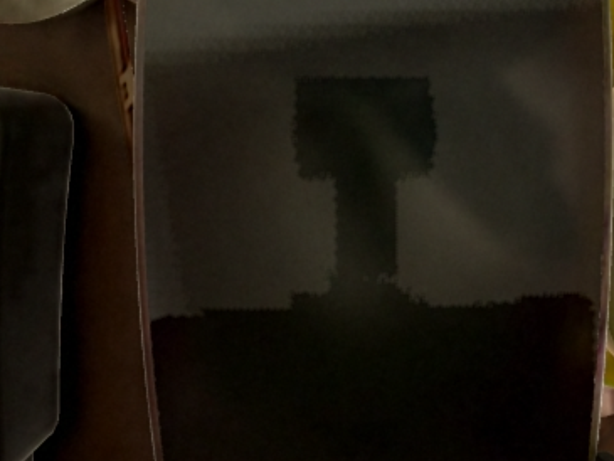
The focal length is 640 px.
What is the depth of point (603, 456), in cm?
10.0
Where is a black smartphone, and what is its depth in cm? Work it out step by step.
Position in the image: (308, 217)
Edge pixels: (137, 271), (610, 271)
Span in the image = 610 - 137 = 473 px
Real span ≈ 7.5 cm
Depth = focal length × real span / span in the image = 640 × 7.5 / 473 = 10.1 cm
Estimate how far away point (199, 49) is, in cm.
9.3
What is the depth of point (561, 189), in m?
0.10
